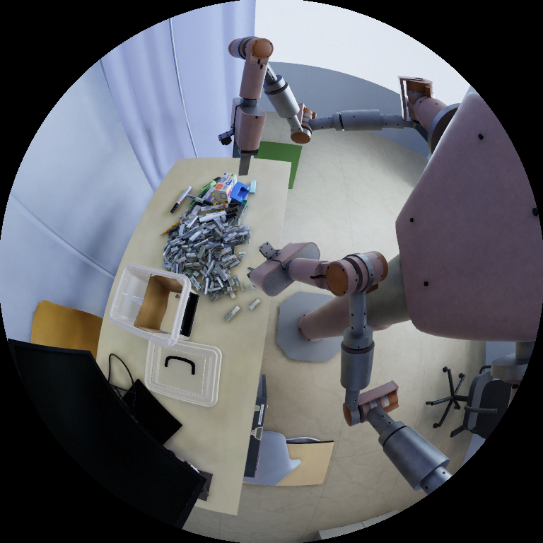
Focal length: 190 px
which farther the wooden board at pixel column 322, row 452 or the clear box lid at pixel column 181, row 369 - The wooden board.
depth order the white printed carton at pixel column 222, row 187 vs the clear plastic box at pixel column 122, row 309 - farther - The white printed carton.
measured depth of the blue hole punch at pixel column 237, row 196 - 64 cm.
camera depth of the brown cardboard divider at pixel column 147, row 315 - 42 cm.
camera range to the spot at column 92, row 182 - 71 cm.
